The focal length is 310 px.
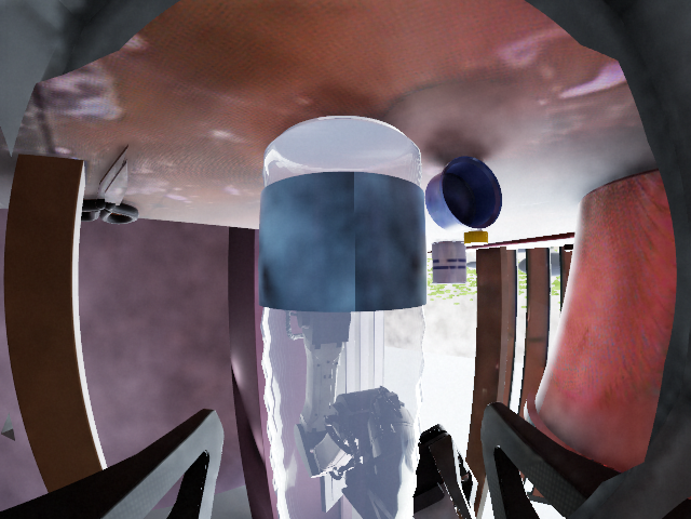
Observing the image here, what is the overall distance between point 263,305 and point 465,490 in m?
0.24

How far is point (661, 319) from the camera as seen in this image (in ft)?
0.29

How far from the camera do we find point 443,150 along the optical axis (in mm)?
122

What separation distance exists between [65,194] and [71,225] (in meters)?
0.01

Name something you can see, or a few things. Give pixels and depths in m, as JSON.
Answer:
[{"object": "water bottle", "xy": [311, 256], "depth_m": 0.087}, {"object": "blue striped white can", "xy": [450, 251], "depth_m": 0.437}, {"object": "long thin rod", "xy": [509, 242], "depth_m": 0.422}, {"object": "scissors", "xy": [109, 186], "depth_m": 0.132}]

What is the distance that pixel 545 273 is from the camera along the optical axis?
1132mm

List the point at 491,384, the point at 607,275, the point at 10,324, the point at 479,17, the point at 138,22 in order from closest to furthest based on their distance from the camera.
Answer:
the point at 138,22 < the point at 479,17 < the point at 10,324 < the point at 607,275 < the point at 491,384

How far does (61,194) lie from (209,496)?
137mm

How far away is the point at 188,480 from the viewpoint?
0.238 feet

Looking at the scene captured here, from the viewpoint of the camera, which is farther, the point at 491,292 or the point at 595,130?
the point at 491,292

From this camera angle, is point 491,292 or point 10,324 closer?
point 10,324

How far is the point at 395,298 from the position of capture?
89 millimetres

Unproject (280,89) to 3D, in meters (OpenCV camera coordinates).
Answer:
(-0.019, -0.048, 0.078)

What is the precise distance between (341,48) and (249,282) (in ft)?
5.60

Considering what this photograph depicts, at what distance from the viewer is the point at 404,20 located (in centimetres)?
5.1

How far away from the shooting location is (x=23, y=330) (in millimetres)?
79

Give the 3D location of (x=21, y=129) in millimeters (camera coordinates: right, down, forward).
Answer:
(-121, -49, 62)

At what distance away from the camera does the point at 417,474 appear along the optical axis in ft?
0.72
